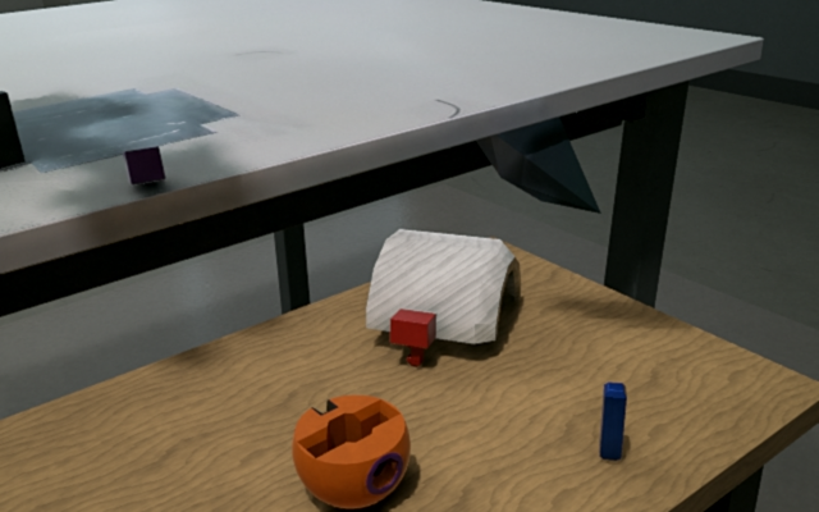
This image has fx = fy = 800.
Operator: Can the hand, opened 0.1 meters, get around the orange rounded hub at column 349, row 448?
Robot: Yes.
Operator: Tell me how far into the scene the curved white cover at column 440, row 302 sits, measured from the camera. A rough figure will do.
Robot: 0.41 meters.
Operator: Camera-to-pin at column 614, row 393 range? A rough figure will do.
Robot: 0.32 meters.
